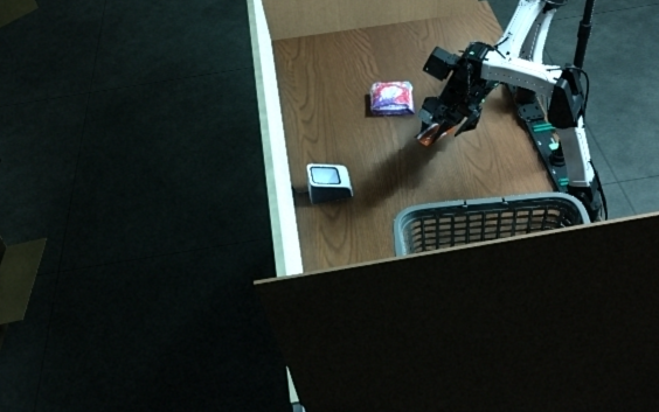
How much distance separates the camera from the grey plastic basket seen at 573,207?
~1.62 metres.
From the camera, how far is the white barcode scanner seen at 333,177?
~2.04 metres.
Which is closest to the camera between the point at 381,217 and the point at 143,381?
The point at 381,217.
